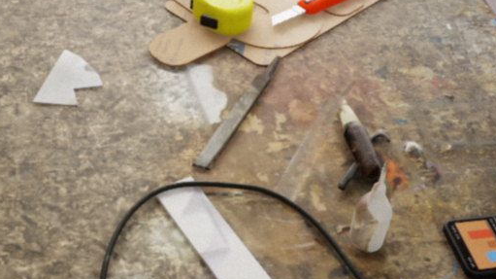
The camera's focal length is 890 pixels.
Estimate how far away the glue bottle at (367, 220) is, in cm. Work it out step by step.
True size ≈ 3.8 cm
Opposite edges: (353, 216), (388, 227)
Size in pixels = √((388 - 353)² + (227 - 216)²) = 37 px
Distance from the camera = focal length · true size / size in pixels = 890 · 3.8 / 37 = 91.4 cm
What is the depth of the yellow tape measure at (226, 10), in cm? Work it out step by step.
True size ≈ 8.8 cm
Opposite edges: (192, 10), (253, 10)
Size in pixels = 253 - 192 = 61 px
Distance from the camera = focal length · true size / size in pixels = 890 · 8.8 / 61 = 128.4 cm
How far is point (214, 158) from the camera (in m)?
1.051
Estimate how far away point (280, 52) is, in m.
1.232
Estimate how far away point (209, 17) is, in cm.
123.1
